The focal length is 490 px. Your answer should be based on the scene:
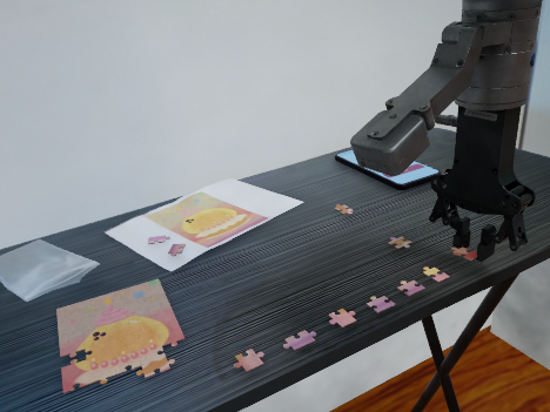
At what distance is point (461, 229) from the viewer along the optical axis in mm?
482

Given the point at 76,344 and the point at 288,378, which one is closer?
the point at 288,378

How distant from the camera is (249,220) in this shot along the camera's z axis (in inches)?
24.34

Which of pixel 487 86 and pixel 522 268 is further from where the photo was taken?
pixel 522 268

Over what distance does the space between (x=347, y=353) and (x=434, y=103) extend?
211 millimetres

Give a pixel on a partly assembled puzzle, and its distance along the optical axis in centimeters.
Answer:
(141, 308), 46.7 centimeters

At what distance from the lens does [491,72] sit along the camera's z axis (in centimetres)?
38.9

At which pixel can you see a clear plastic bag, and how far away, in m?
(21, 272), 0.540 m

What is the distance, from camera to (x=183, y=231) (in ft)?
1.985

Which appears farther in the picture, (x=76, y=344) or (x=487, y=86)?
(x=76, y=344)

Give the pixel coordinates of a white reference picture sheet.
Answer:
(222,213)

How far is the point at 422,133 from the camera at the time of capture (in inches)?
13.74

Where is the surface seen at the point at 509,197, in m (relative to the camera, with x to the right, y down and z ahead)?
(0.201, -0.007, 0.424)

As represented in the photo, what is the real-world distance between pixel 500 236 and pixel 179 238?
1.151ft

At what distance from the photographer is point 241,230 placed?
0.592 m

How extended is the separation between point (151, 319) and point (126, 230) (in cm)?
20.0

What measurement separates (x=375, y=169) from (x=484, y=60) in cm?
12.7

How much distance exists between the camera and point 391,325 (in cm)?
42.4

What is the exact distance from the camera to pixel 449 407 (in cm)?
88.2

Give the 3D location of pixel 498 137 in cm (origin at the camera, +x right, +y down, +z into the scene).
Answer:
(18.6, -5.6, 41.4)
